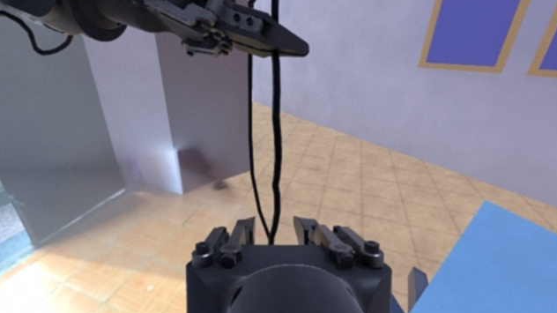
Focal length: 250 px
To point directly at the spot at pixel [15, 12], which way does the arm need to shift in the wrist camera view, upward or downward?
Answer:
up
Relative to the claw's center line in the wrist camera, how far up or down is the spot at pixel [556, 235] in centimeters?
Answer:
4.3 down
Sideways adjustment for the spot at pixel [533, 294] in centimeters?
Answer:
25.0 to the right
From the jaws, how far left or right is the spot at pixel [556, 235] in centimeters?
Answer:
35.4 to the right
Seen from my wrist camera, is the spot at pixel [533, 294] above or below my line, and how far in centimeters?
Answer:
7.4 down
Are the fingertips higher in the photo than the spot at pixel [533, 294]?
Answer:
yes
